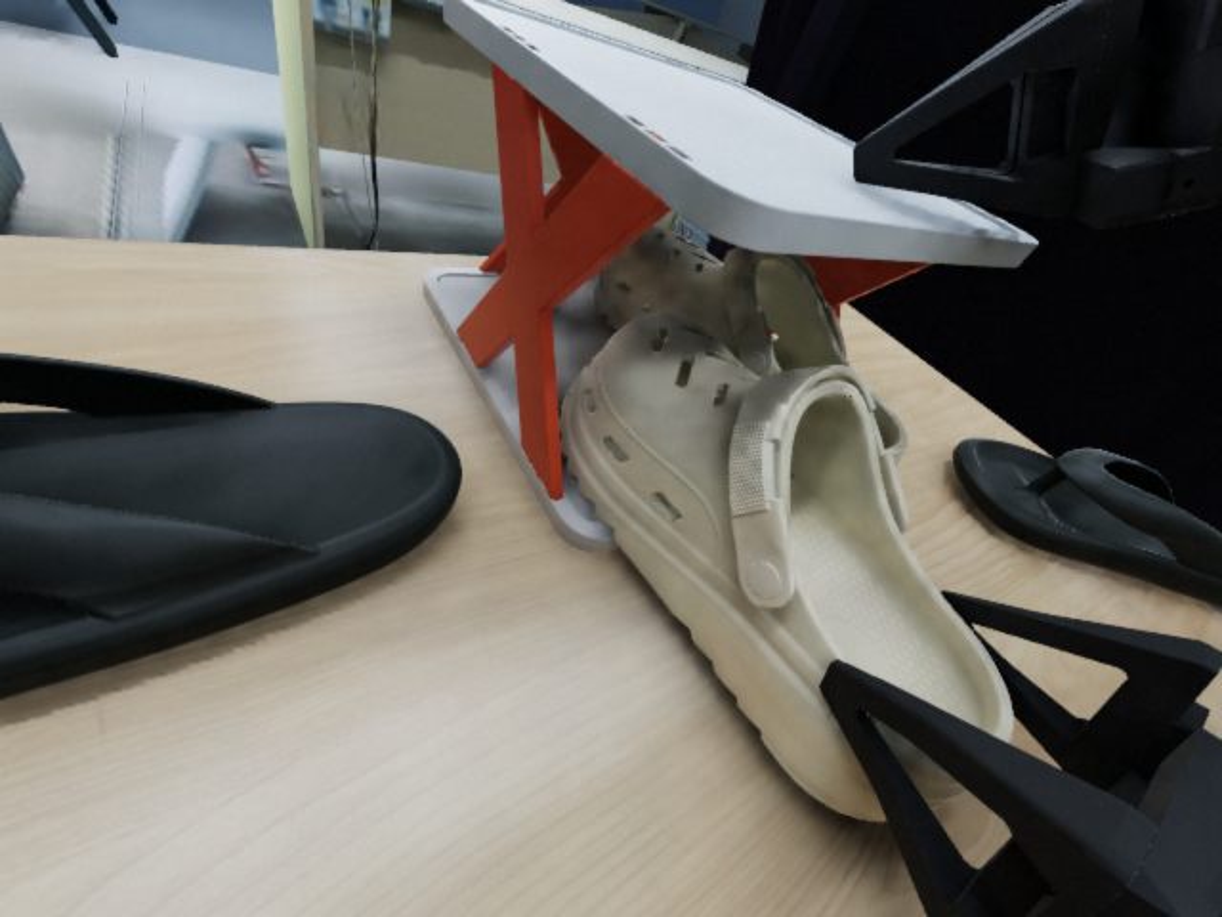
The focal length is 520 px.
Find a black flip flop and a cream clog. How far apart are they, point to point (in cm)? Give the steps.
Black flip flop: at (188, 480), depth: about 20.1 cm
Cream clog: at (695, 461), depth: about 22.1 cm
Difference in the image plane: about 20.0 cm
Depth difference = 22.1 - 20.1 = 2.0 cm
Distance = sqrt(difference in the image plane^2 + depth difference^2) = sqrt(20.0^2 + 2.0^2) = 20.1 cm
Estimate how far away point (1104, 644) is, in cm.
17.9
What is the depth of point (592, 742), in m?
0.198
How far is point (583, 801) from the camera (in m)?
0.183
